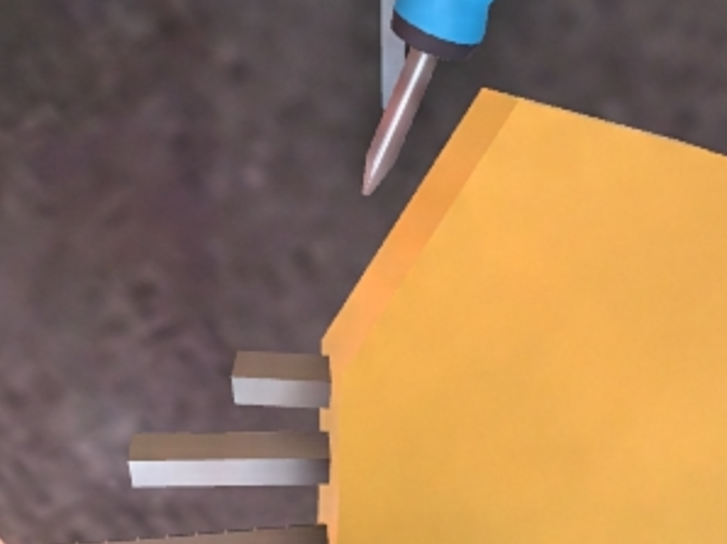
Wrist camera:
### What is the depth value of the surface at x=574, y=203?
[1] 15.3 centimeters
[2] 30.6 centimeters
1

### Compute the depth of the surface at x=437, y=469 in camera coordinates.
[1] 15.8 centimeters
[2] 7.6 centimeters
1

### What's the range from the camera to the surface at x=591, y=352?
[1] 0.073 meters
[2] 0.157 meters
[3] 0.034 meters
2

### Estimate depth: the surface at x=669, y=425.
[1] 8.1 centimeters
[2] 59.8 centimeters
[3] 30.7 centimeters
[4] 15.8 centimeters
4

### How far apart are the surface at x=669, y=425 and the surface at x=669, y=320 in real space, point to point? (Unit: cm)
1.0 centimeters

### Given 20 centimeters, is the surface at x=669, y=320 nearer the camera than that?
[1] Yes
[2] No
1

